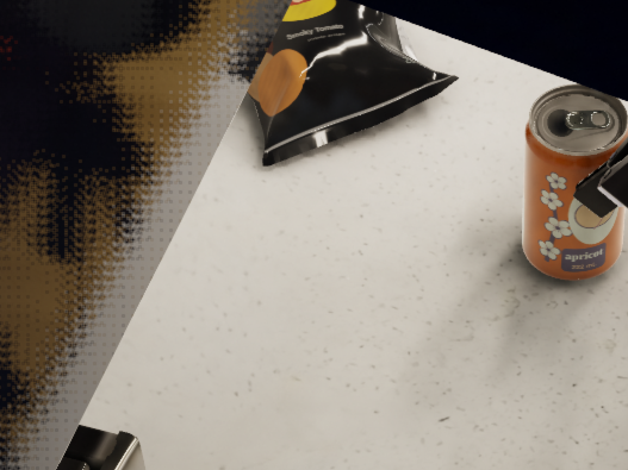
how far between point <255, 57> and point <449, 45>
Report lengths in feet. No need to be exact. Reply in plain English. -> The distance from point <255, 57> to point <449, 45> is 3 feet.
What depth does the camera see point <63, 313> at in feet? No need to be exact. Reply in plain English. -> The estimated depth of point <63, 313> from the camera is 2 feet.
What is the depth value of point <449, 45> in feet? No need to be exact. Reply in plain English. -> The depth of point <449, 45> is 5 feet.
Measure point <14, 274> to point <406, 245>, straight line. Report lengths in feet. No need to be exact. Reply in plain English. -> The actual distance between point <14, 274> and point <406, 245> is close to 3 feet.
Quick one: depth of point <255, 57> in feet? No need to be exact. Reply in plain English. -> Point <255, 57> has a depth from the camera of 2 feet.
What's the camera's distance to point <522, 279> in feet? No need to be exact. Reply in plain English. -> The range from the camera to point <522, 279> is 4 feet.
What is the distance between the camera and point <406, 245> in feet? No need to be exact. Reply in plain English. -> Measured from the camera, point <406, 245> is 5 feet away.
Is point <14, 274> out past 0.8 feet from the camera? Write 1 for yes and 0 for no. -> 1
